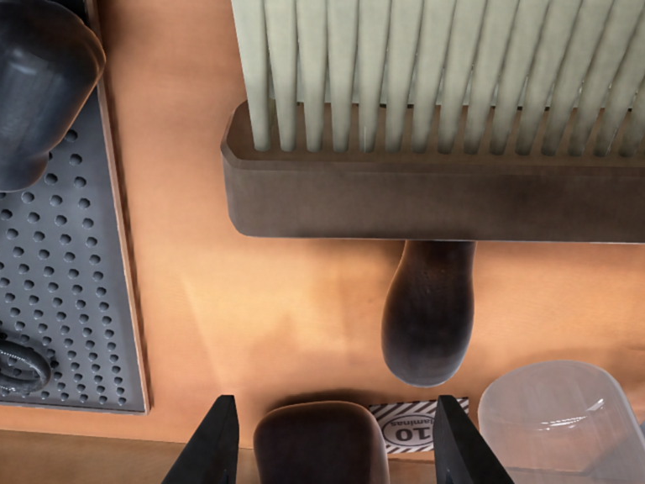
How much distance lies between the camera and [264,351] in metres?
0.23

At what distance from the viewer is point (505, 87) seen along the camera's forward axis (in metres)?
0.11

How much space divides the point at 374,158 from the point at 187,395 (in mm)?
170

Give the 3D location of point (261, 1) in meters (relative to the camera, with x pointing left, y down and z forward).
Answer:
(0.011, -0.044, 0.101)

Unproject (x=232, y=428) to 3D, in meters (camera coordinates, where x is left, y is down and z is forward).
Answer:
(0.019, 0.040, 0.119)

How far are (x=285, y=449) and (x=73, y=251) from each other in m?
0.12

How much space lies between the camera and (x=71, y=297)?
0.20 m

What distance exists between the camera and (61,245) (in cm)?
18.1

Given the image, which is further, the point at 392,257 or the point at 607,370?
the point at 607,370

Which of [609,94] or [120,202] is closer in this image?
[609,94]

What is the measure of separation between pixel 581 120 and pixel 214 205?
10.6 centimetres

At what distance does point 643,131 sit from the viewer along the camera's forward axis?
4.58 inches

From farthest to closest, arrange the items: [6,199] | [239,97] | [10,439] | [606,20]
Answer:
[10,439] → [6,199] → [239,97] → [606,20]

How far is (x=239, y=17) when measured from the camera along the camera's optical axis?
0.10 metres

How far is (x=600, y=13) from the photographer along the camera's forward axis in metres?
0.10

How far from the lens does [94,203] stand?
0.553 feet

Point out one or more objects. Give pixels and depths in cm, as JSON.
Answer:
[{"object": "short black screwdriver", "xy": [8, 51], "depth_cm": 11.0}]
